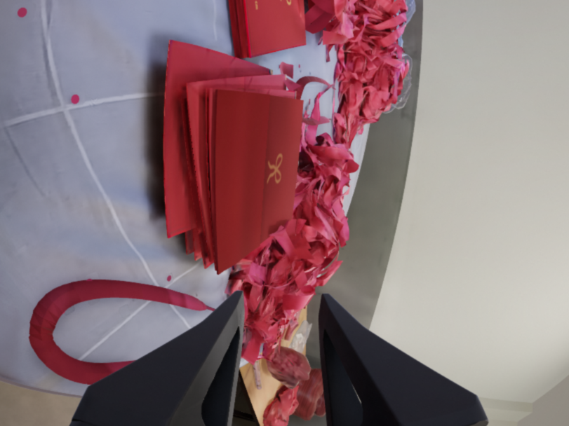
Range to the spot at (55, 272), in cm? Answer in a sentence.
The range from the camera to the spot at (55, 272) is 13.2 cm.
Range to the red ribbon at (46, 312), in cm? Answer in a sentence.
The range from the camera to the red ribbon at (46, 312) is 12.2 cm.
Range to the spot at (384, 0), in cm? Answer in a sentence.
The range from the camera to the spot at (384, 0) is 46.4 cm.
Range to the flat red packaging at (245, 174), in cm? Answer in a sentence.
The range from the camera to the flat red packaging at (245, 174) is 22.4 cm.
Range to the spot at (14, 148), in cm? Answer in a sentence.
The range from the camera to the spot at (14, 148) is 9.7 cm.
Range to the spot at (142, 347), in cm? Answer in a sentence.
The range from the camera to the spot at (142, 347) is 21.0 cm.
